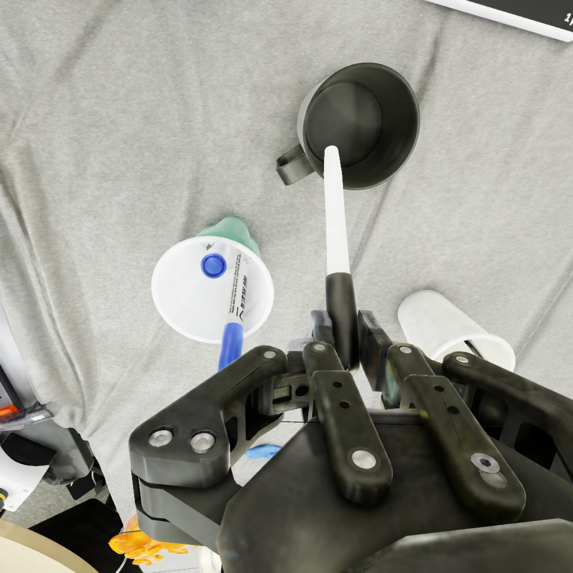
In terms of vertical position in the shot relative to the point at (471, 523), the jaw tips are further up.
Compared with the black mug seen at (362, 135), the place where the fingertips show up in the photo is lower.
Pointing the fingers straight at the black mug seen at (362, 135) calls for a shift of 4.4 cm right and 10.6 cm up.
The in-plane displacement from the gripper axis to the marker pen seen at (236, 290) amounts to 7.1 cm left and 3.0 cm down.
